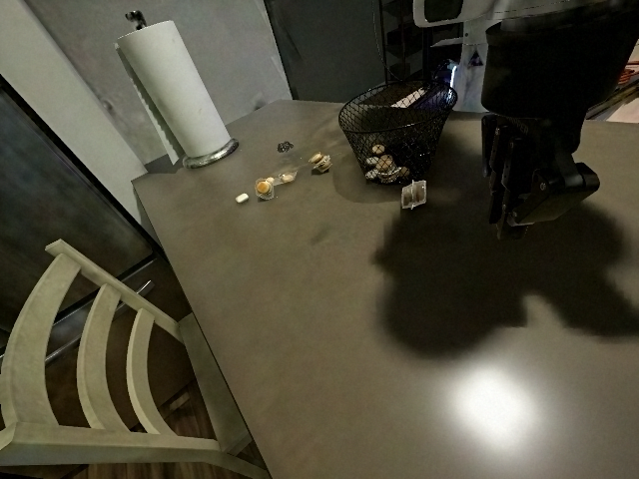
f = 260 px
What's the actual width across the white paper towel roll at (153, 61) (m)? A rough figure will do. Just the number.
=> 0.16
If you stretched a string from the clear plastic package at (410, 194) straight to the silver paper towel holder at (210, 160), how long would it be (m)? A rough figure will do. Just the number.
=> 0.59
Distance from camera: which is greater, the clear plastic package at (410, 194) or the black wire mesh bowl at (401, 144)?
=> black wire mesh bowl
